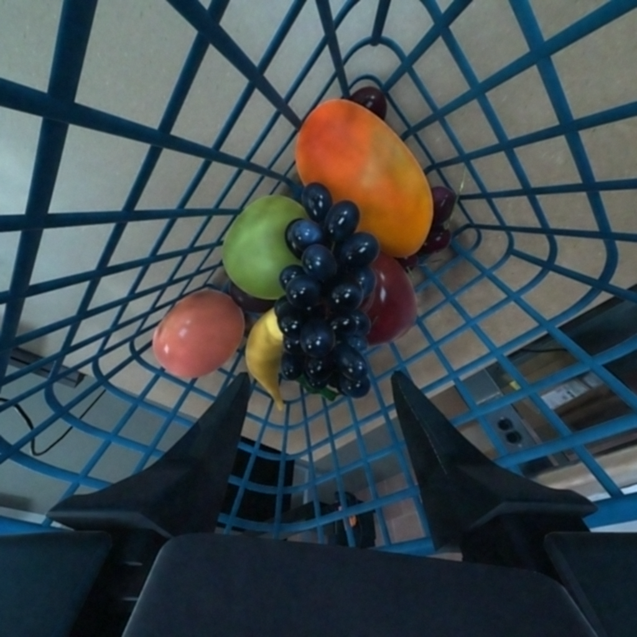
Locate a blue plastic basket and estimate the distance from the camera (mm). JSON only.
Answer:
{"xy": [61, 102], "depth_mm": 49}

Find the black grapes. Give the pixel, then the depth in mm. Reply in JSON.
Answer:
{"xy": [321, 332], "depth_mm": 107}

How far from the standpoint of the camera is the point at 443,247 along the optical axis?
0.189 meters

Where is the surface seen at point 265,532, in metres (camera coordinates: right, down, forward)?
(-0.125, 0.505, 0.564)

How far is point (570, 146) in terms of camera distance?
9.5 cm

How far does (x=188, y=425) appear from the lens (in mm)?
211

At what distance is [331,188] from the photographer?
0.138 meters

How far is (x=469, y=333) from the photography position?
26.8cm

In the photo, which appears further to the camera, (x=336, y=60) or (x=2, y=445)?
(x=2, y=445)

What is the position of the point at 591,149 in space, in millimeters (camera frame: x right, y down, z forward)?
(194, -120, 170)

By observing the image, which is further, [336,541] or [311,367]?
[336,541]

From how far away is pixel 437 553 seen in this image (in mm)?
138

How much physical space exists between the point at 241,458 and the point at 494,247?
832mm

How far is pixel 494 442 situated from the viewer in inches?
5.46

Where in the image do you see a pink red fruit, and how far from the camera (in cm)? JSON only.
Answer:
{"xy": [190, 349], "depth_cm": 17.5}

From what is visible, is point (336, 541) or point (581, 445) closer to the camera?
point (581, 445)

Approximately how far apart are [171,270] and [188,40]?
161 mm

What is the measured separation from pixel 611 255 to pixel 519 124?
11.0 cm

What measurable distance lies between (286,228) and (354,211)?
40mm

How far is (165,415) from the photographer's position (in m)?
0.203
